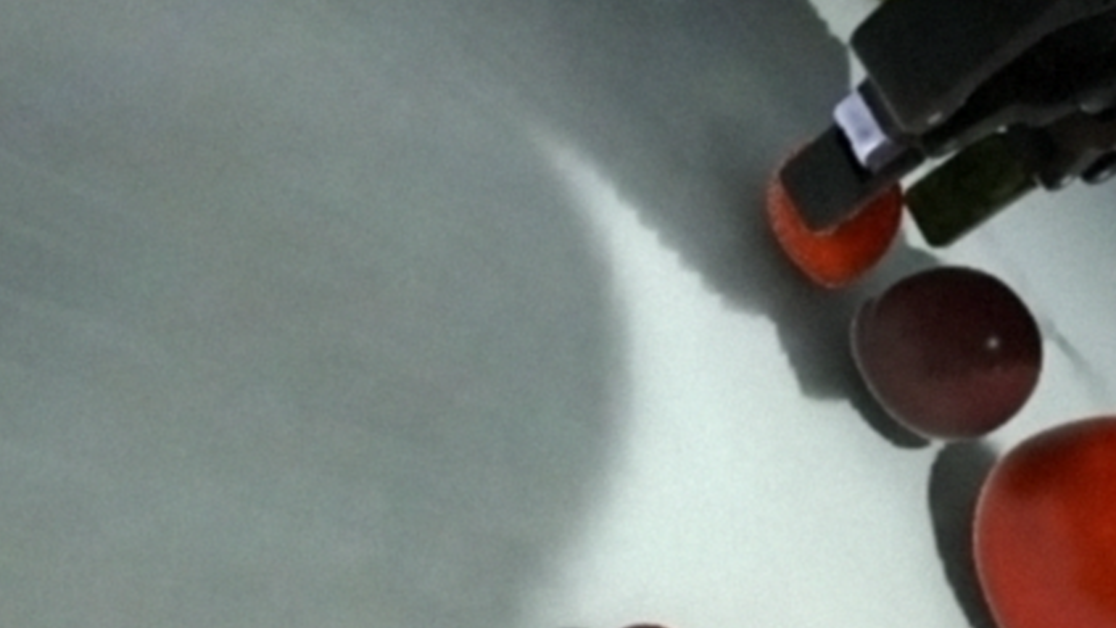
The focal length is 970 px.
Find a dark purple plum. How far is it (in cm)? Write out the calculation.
Location: (956, 323)
Edge pixels: (906, 277), (997, 429)
Size in pixels = √((997 − 906)² + (429 − 277)²) = 177 px
True size ≈ 4.7 cm
Distance from the camera = focal length × true size ÷ size in pixels = 970 × 4.7 ÷ 177 = 25.8 cm
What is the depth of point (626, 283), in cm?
24.0
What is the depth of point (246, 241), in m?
0.174
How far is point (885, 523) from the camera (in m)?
0.254
